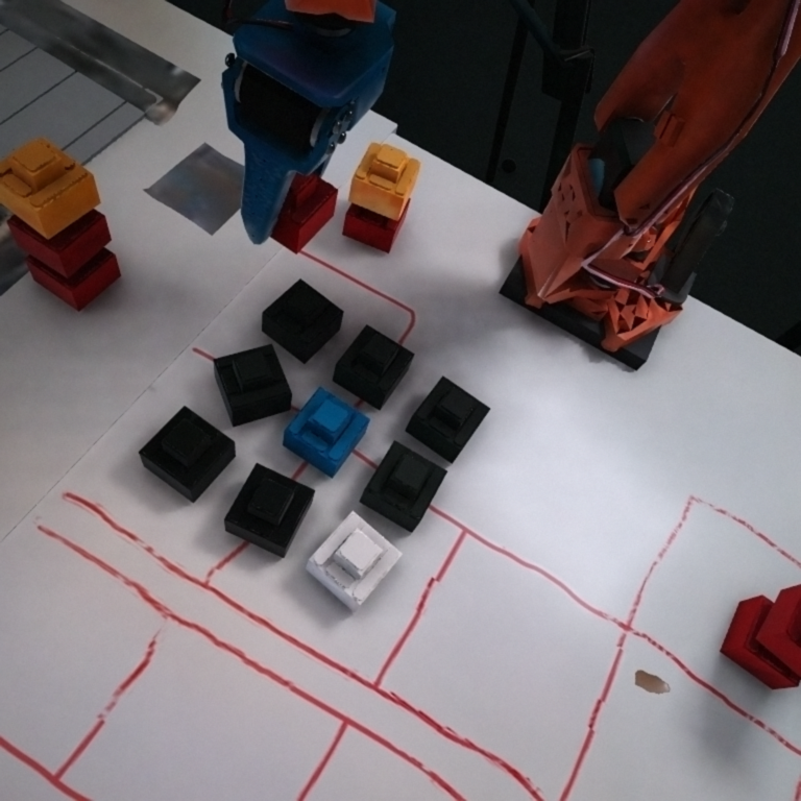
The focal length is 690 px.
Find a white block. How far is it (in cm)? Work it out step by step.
Pixel: (357, 550)
Edge pixels: (328, 589), (377, 532)
Span in the image = sqrt((377 - 328)^2 + (589 - 532)^2) = 75 px
Actual span: about 3.6 cm
Depth = focal length * actual span / span in the image = 690 * 3.6 / 75 = 33.1 cm
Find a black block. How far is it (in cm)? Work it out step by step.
Pixel: (166, 455)
Edge pixels: (158, 431), (217, 475)
Span in the image = sqrt((217 - 158)^2 + (475 - 431)^2) = 74 px
Actual span: about 3.6 cm
Depth = focal length * actual span / span in the image = 690 * 3.6 / 74 = 33.6 cm
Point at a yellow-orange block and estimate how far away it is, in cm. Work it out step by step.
Pixel: (44, 186)
Edge pixels: (21, 219), (69, 157)
Span in the image = sqrt((69 - 21)^2 + (219 - 157)^2) = 78 px
Actual span: about 3.7 cm
Depth = focal length * actual span / span in the image = 690 * 3.7 / 78 = 32.7 cm
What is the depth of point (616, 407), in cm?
41.7
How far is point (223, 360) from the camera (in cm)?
35.6
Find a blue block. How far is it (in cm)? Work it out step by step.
Pixel: (323, 418)
Edge pixels: (305, 460), (344, 402)
Span in the image = sqrt((344 - 305)^2 + (460 - 402)^2) = 70 px
Actual span: about 3.7 cm
Depth = focal length * actual span / span in the image = 690 * 3.7 / 70 = 36.5 cm
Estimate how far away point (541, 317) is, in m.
0.436
